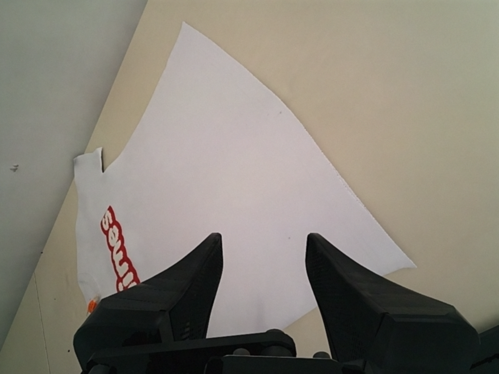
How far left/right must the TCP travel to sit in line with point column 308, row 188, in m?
0.051 meters right
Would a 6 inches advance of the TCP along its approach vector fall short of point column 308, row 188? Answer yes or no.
No
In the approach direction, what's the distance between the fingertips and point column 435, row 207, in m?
0.054 meters
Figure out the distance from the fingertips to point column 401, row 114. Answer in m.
0.173 meters
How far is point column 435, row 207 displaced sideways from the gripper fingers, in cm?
14.1 centimeters right
